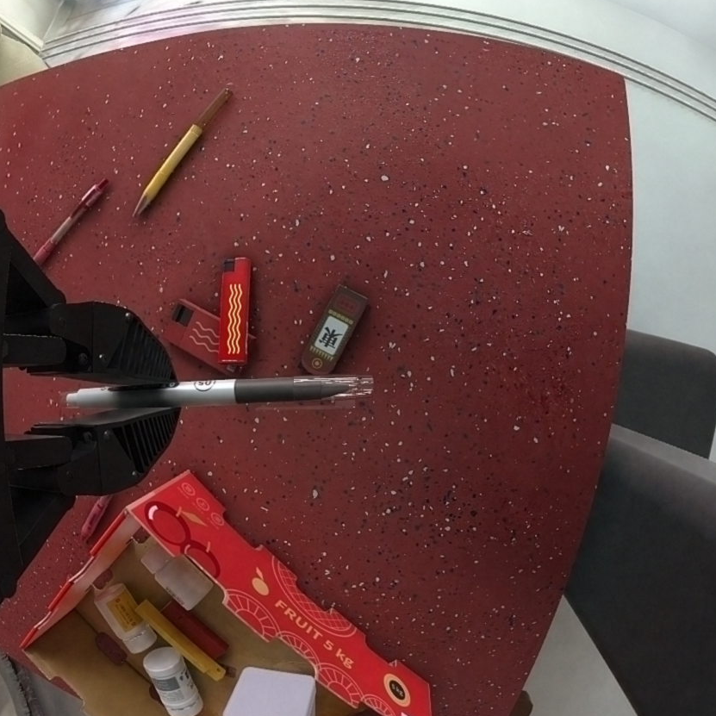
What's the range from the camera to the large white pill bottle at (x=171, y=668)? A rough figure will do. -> 29 centimetres
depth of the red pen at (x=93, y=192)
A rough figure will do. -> 31 centimetres
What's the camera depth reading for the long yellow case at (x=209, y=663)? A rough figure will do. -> 30 centimetres
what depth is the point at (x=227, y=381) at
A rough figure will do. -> 16 centimetres
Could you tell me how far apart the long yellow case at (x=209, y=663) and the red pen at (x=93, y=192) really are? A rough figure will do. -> 44 centimetres
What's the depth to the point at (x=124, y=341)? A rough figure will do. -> 13 centimetres
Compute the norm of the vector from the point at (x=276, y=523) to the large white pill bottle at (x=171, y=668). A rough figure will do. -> 19 centimetres
